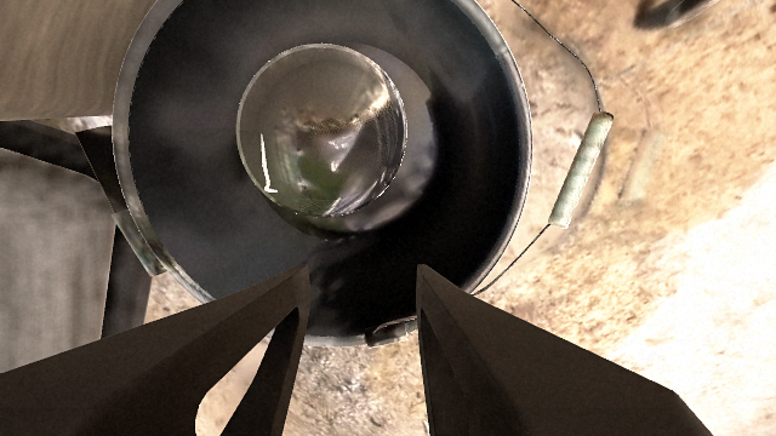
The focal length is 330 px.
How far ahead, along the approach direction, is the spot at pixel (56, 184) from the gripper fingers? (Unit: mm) 187 mm.
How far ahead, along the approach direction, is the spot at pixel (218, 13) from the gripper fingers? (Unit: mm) 178 mm.
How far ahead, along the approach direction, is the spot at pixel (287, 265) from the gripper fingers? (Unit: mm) 206 mm.
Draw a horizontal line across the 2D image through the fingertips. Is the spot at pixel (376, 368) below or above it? Below.
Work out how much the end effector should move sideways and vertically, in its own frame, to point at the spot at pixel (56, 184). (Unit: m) Left: 0.284 m, then down: 0.030 m.
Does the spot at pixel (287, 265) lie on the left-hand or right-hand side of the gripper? Left.
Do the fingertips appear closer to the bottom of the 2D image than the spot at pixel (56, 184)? Yes.
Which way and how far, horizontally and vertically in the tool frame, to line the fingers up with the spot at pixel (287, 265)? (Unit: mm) Left: 97 mm, then down: 126 mm.
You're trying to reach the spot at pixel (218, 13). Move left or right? Left.
